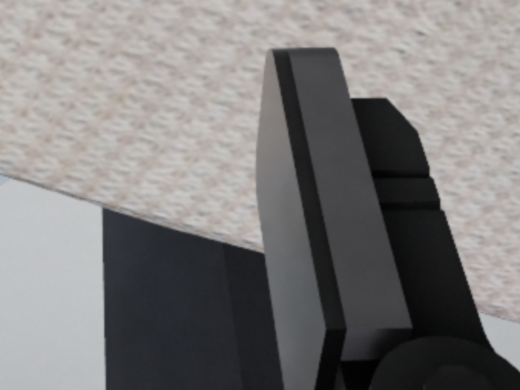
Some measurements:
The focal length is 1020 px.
How much does the wrist need to advance for the fingertips to be even with the spot at (x=192, y=364)?
[A] 0.385 metres [B] 0.218 metres [C] 0.123 metres
B
gripper to the spot at (x=192, y=364): go left or go right?
[A] left [B] right
B
